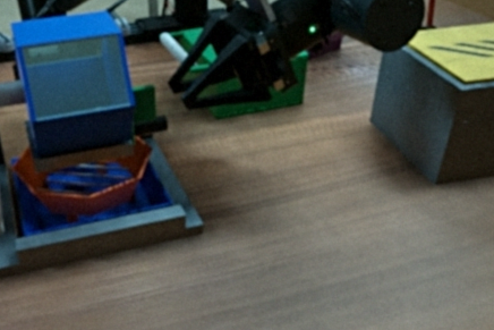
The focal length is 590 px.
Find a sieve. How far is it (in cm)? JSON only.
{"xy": [75, 208], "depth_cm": 58.0}
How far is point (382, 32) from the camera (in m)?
0.49
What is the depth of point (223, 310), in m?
0.51
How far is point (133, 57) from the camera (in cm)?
98.7
